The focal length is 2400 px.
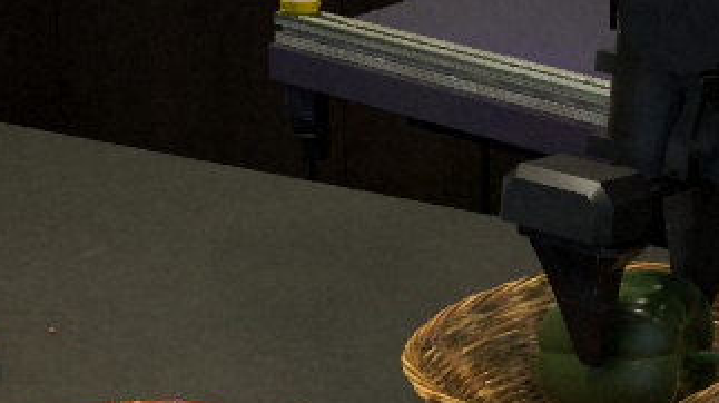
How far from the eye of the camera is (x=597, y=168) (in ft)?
3.601

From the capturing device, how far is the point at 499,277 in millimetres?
1392

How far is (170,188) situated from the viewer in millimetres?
1543

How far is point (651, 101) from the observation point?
1.118 meters

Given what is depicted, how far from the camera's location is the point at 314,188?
154.0 centimetres

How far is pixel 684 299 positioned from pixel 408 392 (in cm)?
16.7

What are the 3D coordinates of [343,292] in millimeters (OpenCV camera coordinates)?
(-9, 52, 1373)

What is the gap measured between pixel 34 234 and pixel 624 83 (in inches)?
18.67

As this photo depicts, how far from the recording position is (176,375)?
1.268 metres

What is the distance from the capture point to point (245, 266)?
1414 mm

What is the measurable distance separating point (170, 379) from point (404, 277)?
187 millimetres

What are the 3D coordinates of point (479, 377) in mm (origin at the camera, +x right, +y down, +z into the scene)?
(60, 87, 1190)

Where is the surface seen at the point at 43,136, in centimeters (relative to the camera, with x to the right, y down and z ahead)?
(-21.4, -4.4, 164.3)

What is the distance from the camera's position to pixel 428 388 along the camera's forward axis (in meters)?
1.102

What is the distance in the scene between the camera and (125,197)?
1.529m
